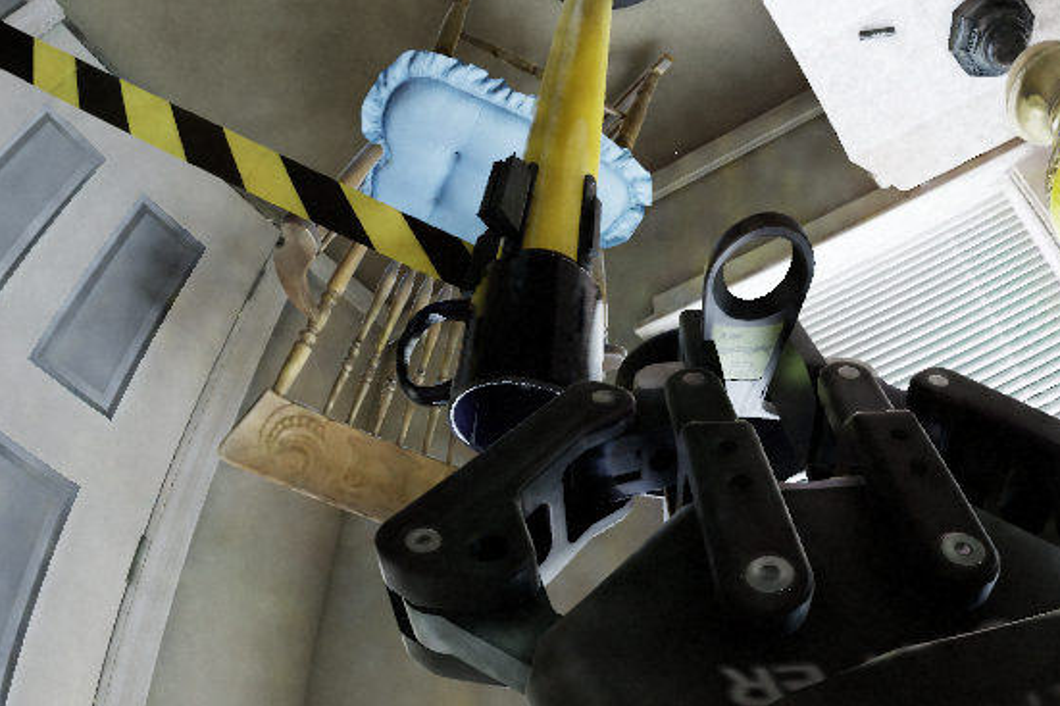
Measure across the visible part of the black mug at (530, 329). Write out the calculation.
Real span ≈ 12.6 cm
Endpoints: (411, 401), (599, 289)
Apparent span = sqrt((599 - 411)^2 + (401 - 289)^2) = 219 px
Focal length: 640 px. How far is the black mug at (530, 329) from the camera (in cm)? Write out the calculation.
Distance from the camera = focal length * real span / apparent span = 640 * 12.6 / 219 = 36.8 cm
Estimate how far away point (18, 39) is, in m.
0.322
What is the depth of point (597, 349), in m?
0.349
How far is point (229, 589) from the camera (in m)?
1.080
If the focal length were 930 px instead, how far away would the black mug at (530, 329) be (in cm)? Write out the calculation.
Distance from the camera = focal length * real span / apparent span = 930 * 12.6 / 219 = 53.5 cm
